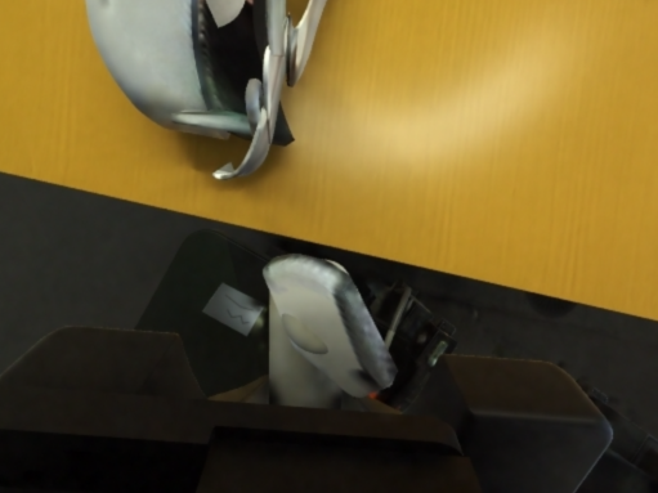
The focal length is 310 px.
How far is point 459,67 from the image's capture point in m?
0.243

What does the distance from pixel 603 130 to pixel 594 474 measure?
0.906ft

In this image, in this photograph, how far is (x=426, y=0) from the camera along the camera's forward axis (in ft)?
0.779

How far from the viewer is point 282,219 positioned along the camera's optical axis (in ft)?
0.815

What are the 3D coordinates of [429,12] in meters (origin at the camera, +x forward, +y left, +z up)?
(0.238, -0.079, 0.185)

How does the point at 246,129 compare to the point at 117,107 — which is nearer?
the point at 246,129

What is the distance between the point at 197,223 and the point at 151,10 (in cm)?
115.9

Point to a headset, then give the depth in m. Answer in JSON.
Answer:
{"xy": [170, 37], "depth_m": 0.142}

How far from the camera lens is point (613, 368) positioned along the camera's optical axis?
132.6 cm

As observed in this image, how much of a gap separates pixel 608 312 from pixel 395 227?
4.974ft

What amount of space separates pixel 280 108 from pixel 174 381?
22.0 centimetres

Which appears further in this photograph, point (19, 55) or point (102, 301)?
point (102, 301)

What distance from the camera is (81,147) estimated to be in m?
0.238

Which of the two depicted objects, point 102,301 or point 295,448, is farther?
point 102,301

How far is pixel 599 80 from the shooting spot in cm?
24.8

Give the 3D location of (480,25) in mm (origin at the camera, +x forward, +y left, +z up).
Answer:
(241, -119, 175)

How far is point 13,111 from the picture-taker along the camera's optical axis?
23.4 centimetres

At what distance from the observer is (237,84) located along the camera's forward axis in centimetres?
15.8
